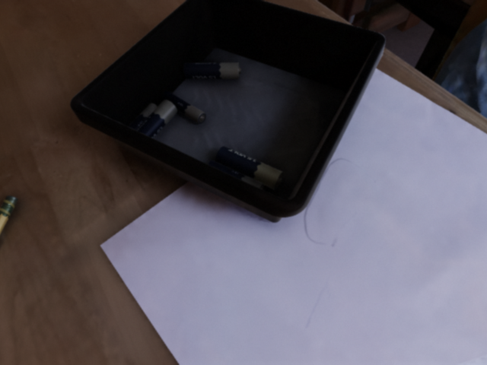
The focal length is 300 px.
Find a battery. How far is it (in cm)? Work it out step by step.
Location: (218, 74)
Endpoints: (183, 70), (240, 70)
Apparent size = 240 - 183 = 57 px
True size ≈ 5.1 cm
Depth = focal length · true size / apparent size = 300 · 5.1 / 57 = 26.8 cm
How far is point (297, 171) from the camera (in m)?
0.221
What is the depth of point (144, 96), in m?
0.241
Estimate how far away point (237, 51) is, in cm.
28.9
